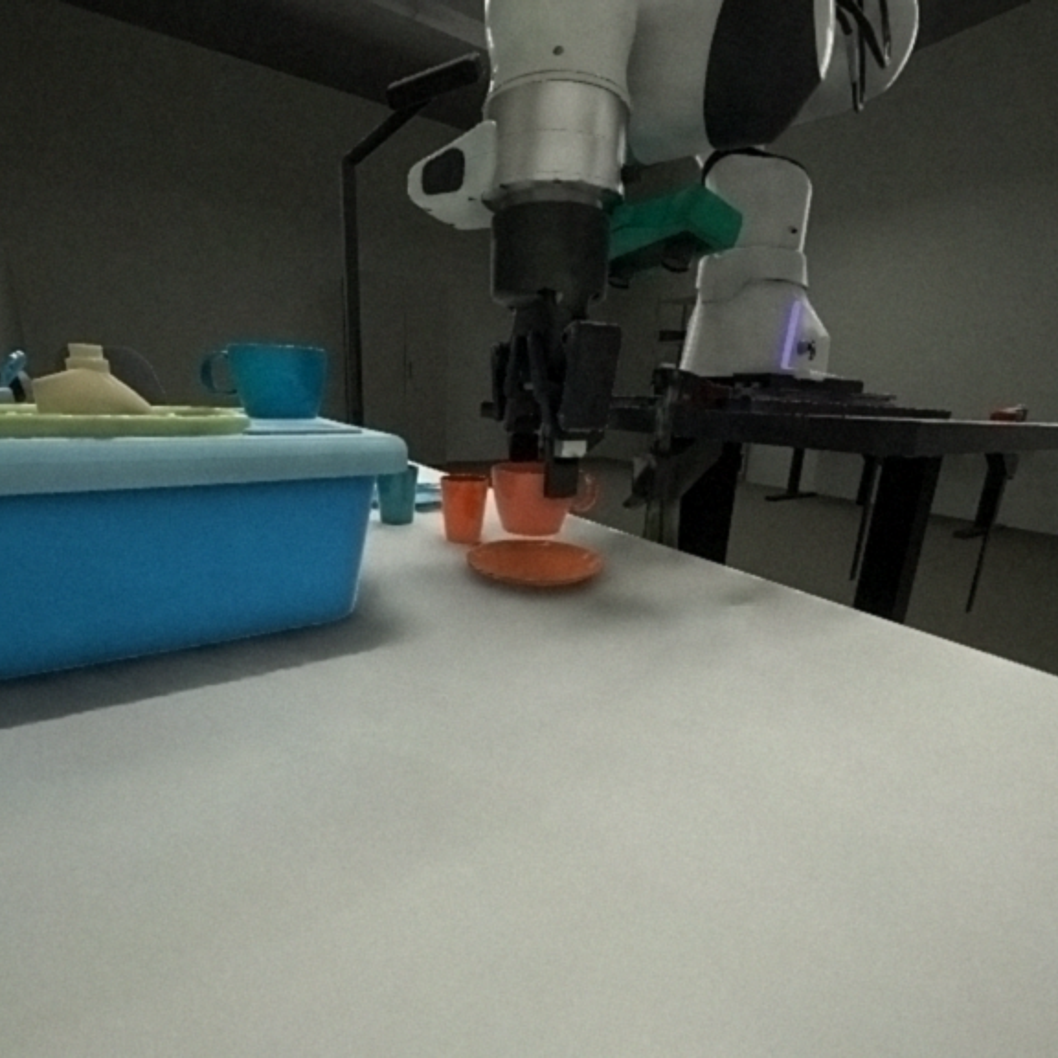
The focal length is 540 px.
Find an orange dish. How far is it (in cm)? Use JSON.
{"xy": [509, 568], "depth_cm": 38.2}
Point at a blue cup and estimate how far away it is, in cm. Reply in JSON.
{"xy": [274, 381], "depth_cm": 32.4}
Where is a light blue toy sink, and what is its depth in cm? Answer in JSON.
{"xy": [105, 471], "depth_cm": 20.6}
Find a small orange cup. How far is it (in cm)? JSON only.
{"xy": [469, 500], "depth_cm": 44.1}
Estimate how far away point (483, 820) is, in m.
0.16
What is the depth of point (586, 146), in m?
0.29
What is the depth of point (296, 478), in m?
0.24
